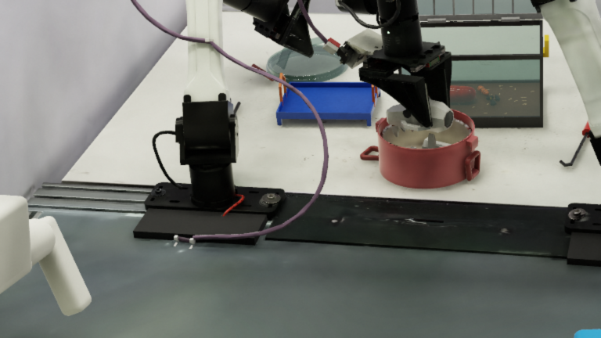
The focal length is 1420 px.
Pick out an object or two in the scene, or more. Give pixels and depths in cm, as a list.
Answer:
- red hook (587, 135): 218.4 cm

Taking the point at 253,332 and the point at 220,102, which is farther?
the point at 220,102

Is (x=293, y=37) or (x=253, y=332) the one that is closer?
(x=253, y=332)

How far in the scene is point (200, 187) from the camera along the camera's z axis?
2.05 m

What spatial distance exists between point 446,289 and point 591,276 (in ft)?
0.62

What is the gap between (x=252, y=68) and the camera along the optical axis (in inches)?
79.48

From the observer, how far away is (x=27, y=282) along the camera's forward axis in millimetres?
1948

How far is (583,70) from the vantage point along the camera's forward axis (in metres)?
1.86

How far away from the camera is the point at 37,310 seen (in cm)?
188.2

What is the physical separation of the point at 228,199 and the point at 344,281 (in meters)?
0.26

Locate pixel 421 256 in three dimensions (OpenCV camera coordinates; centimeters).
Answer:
(16.4, 11.9, 192.7)

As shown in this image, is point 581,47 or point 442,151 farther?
point 442,151

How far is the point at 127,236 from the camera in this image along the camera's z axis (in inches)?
80.25

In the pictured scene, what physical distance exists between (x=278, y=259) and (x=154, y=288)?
0.577 feet

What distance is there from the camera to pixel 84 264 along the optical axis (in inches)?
77.85

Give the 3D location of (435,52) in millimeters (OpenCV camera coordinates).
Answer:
(195, -169, 2046)

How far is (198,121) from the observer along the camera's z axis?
6.659 feet

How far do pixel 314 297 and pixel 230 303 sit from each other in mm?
110
